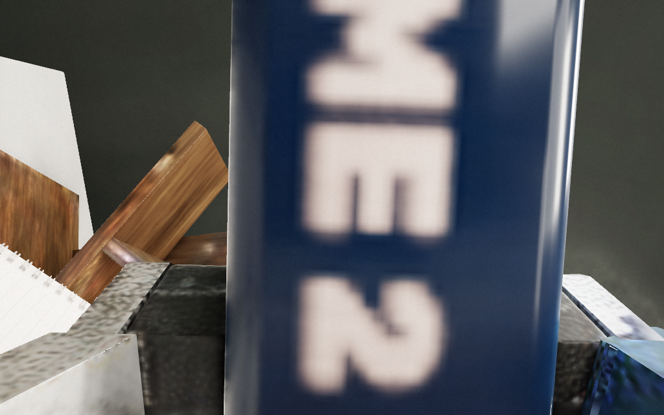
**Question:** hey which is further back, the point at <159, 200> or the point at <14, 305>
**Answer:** the point at <159, 200>

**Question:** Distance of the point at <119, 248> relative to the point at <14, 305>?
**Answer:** about 135 mm

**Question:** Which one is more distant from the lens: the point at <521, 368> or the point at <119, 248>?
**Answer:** the point at <119, 248>

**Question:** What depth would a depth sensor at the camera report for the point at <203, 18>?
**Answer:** about 726 mm

